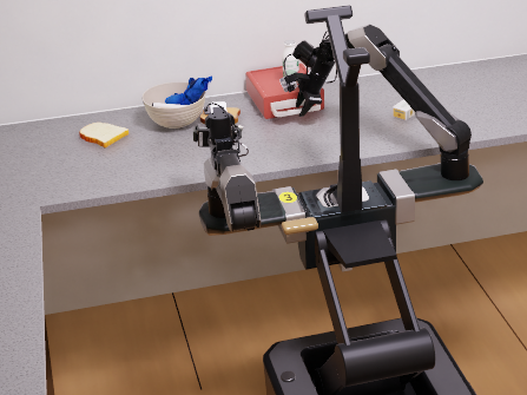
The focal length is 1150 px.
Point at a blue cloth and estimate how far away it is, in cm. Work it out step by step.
Position in the image: (185, 97)
Edges: (175, 104), (209, 76)
Apparent size = √((209 - 175)² + (104 - 76)²) = 44 px
Actual size ≈ 13.8 cm
Distance from the camera = focal length · actual size / apparent size = 1150 · 13.8 / 44 = 360.7 cm
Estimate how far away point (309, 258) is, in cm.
317.1
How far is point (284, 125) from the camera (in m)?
3.537
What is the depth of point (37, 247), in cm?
295.2
